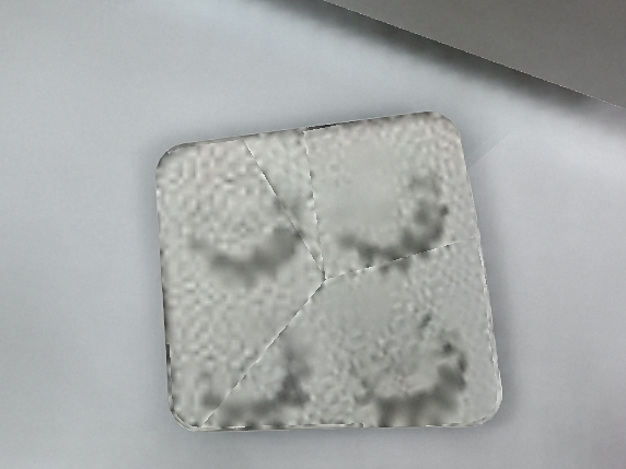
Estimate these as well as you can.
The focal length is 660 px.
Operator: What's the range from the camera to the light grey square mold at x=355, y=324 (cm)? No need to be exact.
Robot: Depth: 16 cm.
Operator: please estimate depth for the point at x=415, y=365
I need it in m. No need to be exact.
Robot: Close to 0.16 m.
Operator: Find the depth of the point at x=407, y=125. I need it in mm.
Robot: Around 162 mm.
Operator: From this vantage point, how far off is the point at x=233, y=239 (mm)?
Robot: That's 161 mm.
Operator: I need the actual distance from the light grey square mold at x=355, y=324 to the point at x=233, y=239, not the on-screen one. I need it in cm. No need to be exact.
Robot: Straight line: 4 cm.
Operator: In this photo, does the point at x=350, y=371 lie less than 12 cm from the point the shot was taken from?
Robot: no
